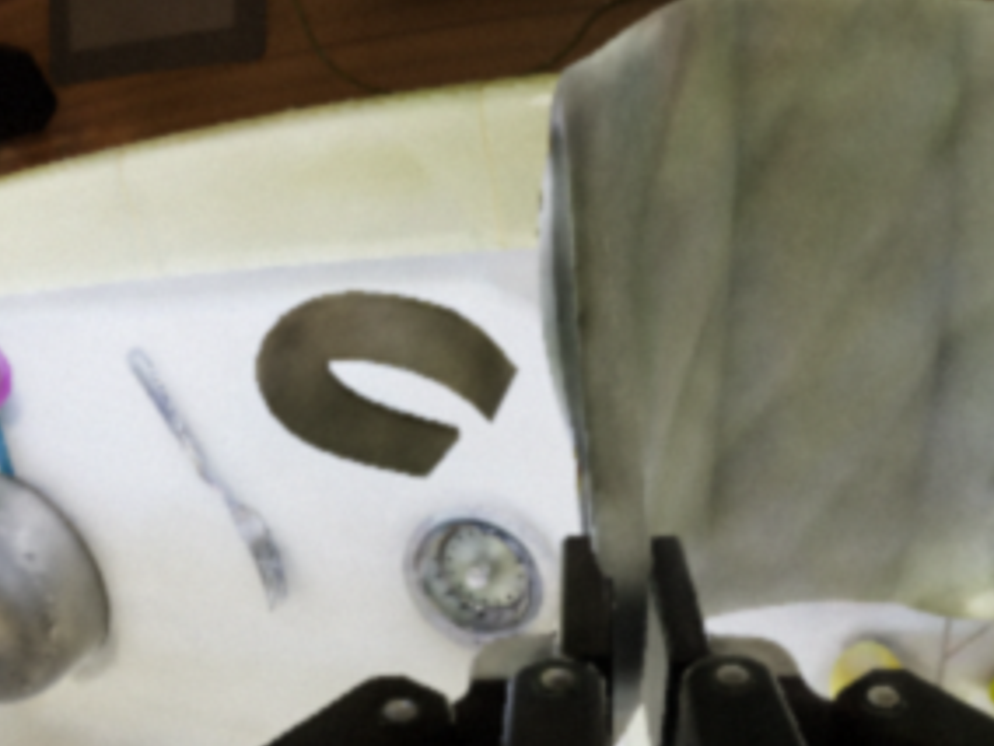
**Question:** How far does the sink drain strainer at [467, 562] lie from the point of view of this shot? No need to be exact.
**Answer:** 60 centimetres

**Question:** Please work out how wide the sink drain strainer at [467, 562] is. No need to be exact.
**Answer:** 8 centimetres

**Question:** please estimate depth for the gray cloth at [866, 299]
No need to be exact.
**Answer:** 23 centimetres

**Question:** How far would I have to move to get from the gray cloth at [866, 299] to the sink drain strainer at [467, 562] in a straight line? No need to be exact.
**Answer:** 42 centimetres

